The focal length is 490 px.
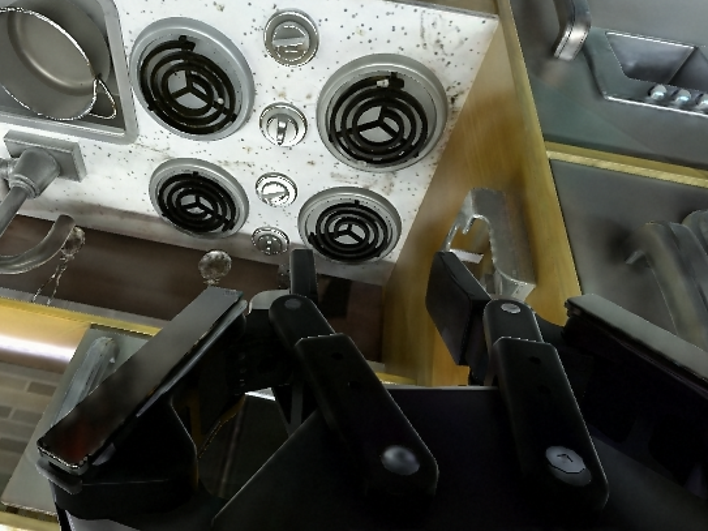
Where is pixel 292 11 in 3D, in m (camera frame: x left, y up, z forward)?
(0.059, 0.230, 0.451)

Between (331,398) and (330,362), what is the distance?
0.033ft

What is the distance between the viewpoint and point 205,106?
0.52 metres

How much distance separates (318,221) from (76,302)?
0.34 m

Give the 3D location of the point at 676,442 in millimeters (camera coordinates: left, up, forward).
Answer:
(-66, -37, 112)

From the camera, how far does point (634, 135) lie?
381 millimetres

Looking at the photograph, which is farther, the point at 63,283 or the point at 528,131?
the point at 63,283

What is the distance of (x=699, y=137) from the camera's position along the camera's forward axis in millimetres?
394

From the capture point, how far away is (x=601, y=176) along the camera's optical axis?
334 mm

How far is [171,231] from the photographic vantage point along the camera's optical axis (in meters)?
0.69

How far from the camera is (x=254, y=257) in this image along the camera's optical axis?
2.353 ft

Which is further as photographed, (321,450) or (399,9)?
(399,9)

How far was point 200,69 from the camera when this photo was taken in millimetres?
481

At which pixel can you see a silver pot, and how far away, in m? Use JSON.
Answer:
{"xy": [48, 63], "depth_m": 0.570}

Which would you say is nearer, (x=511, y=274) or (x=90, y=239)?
(x=511, y=274)

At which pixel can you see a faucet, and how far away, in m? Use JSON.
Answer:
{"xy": [31, 261], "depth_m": 0.470}

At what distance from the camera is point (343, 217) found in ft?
2.09

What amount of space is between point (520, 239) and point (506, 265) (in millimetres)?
26

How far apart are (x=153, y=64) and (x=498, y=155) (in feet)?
1.16
